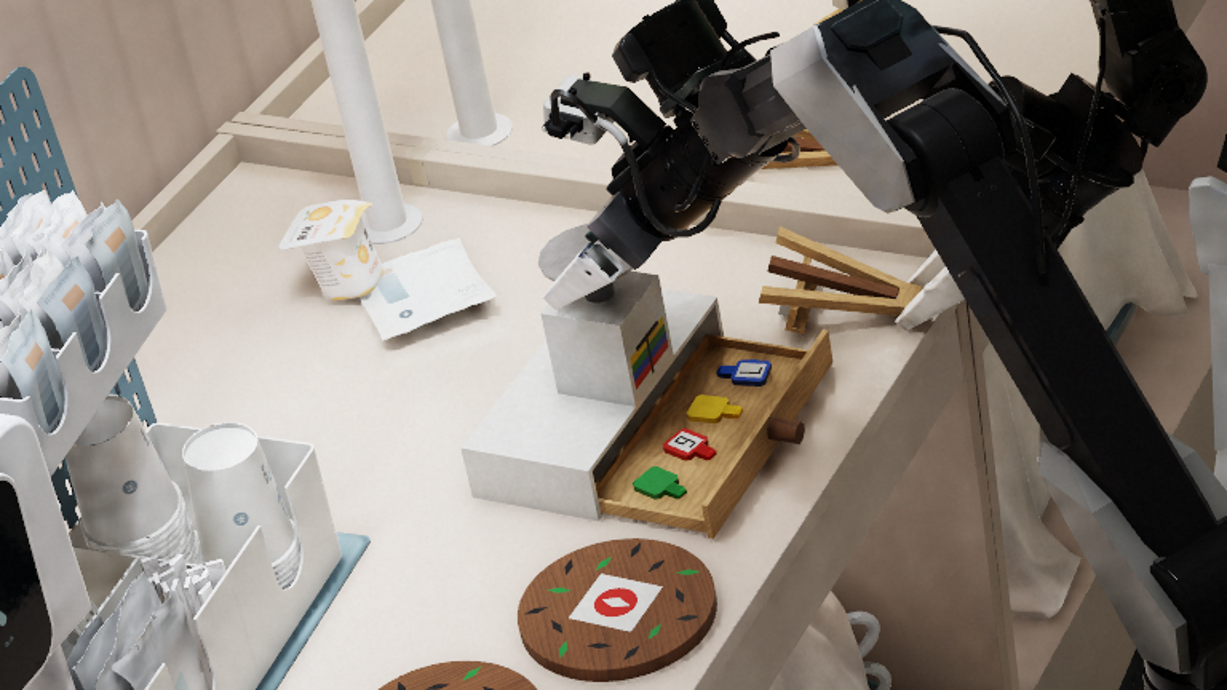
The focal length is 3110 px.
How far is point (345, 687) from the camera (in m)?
2.097
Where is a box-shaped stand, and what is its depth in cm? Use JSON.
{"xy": [585, 443], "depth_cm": 219.9}
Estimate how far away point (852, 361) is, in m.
2.306
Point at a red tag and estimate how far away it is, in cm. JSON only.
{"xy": [689, 441], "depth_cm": 223.9}
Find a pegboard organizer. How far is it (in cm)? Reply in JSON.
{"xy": [262, 630], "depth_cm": 210.4}
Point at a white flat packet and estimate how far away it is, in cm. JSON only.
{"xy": [456, 288], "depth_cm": 243.9}
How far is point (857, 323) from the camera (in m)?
2.344
